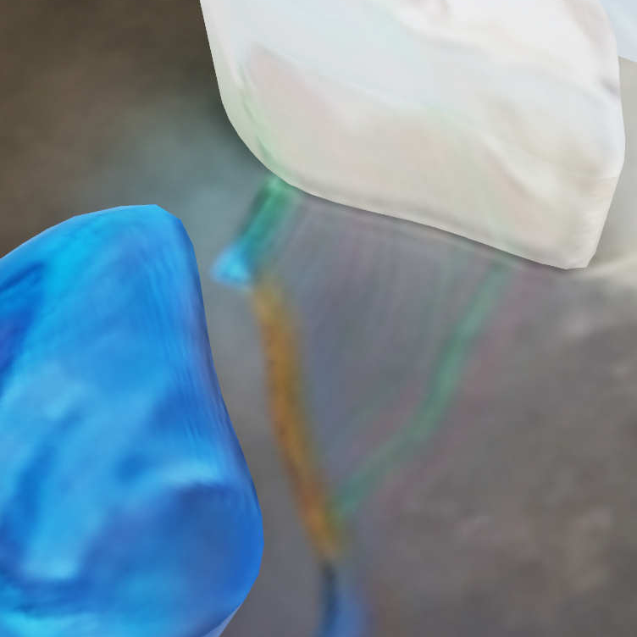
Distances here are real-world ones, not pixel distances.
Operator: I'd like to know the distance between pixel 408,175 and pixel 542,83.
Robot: About 6.4 cm.
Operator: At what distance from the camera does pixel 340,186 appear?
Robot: Estimated at 101.9 cm.
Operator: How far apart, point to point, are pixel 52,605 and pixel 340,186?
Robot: 25.2 cm or so.
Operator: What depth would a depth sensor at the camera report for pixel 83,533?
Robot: Somewhere near 81.5 cm.
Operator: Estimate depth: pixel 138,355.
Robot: 86.9 cm, roughly.
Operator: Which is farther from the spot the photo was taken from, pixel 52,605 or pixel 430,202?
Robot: My answer is pixel 430,202.
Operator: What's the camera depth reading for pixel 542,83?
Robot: It's roughly 96.4 cm from the lens.
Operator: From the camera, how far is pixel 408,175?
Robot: About 100.8 cm from the camera.
